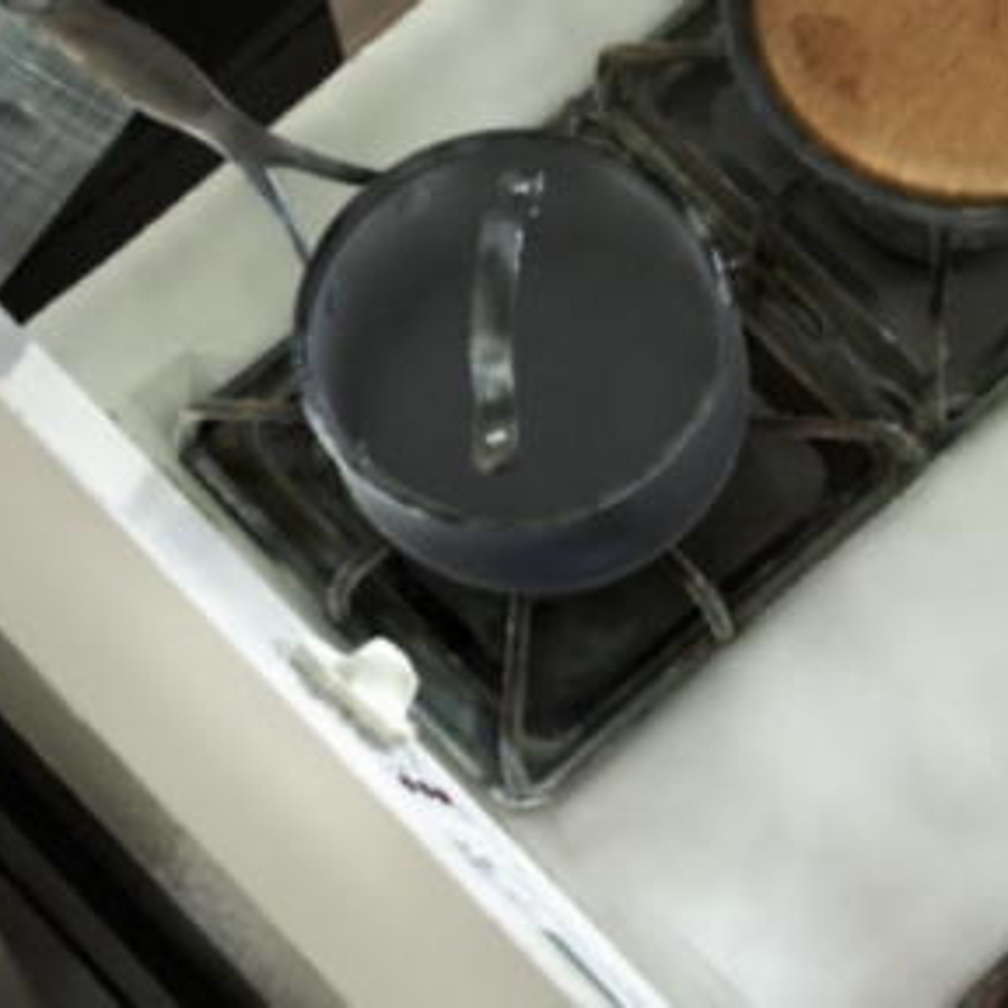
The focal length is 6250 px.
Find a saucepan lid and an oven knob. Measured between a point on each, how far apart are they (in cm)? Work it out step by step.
Saucepan lid: pixel (600, 341), depth ≈ 233.3 cm
Oven knob: pixel (386, 698), depth ≈ 219.6 cm
Gap in the image plane ≈ 14.8 cm
Depth gap = 233.3 - 219.6 = 13.7 cm
Distance = √(gap in the image plane² + depth gap²) = √(14.8² + 13.7²) = 20.2 cm
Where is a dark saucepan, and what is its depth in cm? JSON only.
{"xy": [705, 460], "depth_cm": 235.5}
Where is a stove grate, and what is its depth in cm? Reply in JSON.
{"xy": [656, 43], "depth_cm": 248.8}
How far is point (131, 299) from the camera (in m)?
2.494
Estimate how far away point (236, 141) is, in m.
2.380
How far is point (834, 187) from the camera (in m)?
2.521
